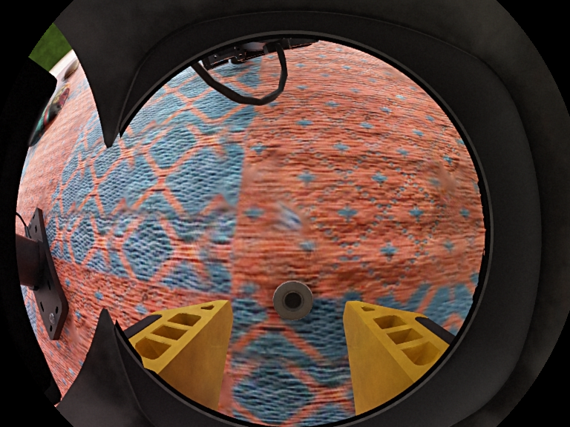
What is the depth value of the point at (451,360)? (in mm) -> 9 millimeters
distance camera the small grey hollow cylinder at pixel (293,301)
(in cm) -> 11.9 centimeters
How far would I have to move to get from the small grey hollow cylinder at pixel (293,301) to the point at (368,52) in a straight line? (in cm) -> 12.6 centimeters
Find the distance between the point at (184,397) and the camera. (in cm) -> 1.0 centimeters
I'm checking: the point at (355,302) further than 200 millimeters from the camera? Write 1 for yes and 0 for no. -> 0
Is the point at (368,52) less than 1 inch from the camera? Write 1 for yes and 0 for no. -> 1
